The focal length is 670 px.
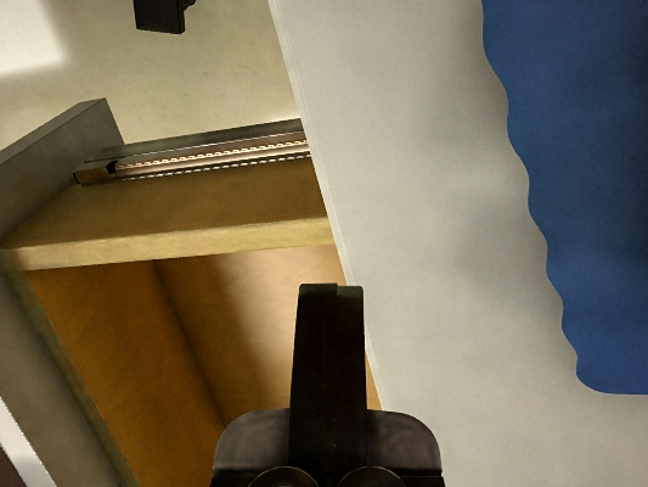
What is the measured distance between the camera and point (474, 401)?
18.7 centimetres

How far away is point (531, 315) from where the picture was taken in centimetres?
16.7

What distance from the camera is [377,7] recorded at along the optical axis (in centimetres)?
13.8

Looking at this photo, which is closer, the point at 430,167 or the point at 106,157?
the point at 430,167

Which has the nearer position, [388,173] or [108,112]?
[388,173]

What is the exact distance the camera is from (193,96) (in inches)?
44.72

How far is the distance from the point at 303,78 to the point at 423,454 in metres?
0.085

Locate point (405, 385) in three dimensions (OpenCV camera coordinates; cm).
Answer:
(2.3, 4.0, 19.0)

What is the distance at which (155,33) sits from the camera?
1.094 m

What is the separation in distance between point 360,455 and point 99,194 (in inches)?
10.75

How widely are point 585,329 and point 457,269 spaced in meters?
0.037

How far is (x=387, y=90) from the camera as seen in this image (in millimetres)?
146

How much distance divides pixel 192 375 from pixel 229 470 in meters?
0.347

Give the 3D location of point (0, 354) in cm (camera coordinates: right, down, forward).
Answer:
(-14.9, 5.1, 31.4)

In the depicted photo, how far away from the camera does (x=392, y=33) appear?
0.140 metres

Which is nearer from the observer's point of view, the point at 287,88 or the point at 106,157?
the point at 106,157

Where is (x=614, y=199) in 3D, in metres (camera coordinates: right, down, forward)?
(0.050, -0.008, 0.114)

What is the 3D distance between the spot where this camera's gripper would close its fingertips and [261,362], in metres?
0.303

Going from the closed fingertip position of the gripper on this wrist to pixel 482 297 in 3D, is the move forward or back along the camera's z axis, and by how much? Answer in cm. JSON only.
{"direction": "forward", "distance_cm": 3.1}

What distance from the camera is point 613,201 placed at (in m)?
0.115

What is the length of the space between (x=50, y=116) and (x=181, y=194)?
40.68 inches

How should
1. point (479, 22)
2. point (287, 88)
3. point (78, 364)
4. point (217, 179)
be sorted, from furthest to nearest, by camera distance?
point (287, 88), point (78, 364), point (217, 179), point (479, 22)

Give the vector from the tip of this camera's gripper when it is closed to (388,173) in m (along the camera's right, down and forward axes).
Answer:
(0.013, -0.031, 0.020)

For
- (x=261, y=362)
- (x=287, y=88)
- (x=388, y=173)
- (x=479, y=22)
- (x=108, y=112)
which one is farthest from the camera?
(x=287, y=88)

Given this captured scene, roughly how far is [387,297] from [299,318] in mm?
57

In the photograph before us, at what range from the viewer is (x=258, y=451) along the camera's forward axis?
0.354 ft

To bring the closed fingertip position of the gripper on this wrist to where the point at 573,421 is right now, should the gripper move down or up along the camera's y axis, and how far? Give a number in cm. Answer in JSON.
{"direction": "down", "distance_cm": 3.4}
